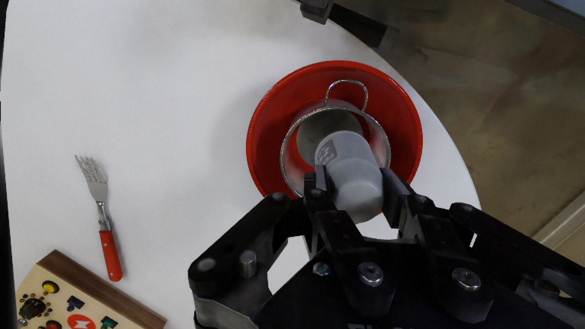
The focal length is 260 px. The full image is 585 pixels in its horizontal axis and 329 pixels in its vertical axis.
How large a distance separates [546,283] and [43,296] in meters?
0.533

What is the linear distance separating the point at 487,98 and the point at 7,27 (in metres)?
1.242

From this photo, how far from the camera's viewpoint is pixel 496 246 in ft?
0.326

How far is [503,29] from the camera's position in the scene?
87.8 centimetres

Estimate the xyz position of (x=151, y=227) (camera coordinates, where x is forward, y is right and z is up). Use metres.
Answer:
(0.344, -0.189, -0.084)

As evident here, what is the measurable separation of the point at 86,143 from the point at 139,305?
0.840ft

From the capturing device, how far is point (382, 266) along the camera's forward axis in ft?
0.236

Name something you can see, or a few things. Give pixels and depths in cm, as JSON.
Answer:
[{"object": "silver pot", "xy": [310, 135], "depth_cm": 28.2}, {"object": "fork", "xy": [99, 194], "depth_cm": 32.6}]

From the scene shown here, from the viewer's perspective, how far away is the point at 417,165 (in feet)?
0.777

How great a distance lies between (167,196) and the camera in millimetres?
326

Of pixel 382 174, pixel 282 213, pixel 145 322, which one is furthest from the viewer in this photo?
pixel 145 322

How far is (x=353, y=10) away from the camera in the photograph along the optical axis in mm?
877

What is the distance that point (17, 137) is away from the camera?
12.04 inches

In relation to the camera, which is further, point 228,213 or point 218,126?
point 228,213

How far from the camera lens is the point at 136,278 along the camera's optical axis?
0.379m

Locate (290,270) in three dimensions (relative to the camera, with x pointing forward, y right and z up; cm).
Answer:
(36.0, -0.3, -14.9)

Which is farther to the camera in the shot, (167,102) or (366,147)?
(167,102)

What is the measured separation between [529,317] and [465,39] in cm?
109.5
